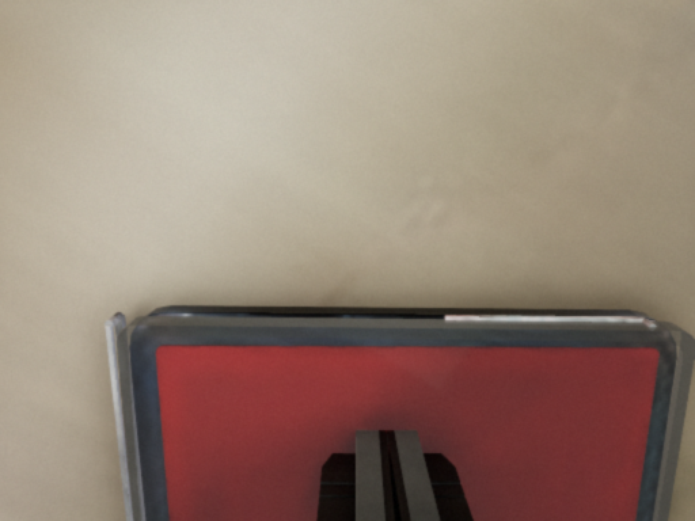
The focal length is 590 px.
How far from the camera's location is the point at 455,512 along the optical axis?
0.354 feet

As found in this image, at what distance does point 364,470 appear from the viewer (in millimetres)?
114

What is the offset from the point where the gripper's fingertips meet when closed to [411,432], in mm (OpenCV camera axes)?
(5, -11, 0)

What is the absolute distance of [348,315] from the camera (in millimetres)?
133

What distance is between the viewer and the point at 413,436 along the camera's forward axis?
12.6 centimetres

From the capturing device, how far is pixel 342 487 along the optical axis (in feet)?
0.378

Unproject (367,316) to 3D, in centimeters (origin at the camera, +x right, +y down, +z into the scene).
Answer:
(0.4, 1.3, 13.3)

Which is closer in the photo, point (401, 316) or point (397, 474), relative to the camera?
point (397, 474)

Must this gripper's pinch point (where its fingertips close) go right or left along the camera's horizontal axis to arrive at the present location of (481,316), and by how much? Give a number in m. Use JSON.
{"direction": "right", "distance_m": 0.021}

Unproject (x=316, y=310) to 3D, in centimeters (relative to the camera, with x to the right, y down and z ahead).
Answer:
(-0.7, 1.1, 13.6)

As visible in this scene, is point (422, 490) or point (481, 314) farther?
point (481, 314)

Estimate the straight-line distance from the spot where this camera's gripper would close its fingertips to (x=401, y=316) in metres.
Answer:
0.036

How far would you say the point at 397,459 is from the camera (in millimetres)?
118

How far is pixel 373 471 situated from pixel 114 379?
59 mm

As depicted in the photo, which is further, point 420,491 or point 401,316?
point 401,316

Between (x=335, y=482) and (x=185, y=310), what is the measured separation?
0.051 metres

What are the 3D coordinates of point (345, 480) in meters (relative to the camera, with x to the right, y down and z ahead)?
(0.000, 0.044, 0.117)

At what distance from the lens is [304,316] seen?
0.133 meters

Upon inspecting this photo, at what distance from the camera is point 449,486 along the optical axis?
0.116 meters

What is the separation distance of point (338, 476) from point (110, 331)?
0.057 meters

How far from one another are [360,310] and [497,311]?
1.24 inches

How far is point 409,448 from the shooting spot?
121 mm

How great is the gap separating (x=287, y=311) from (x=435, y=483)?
4.8 centimetres

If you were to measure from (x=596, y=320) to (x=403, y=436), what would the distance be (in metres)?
0.050
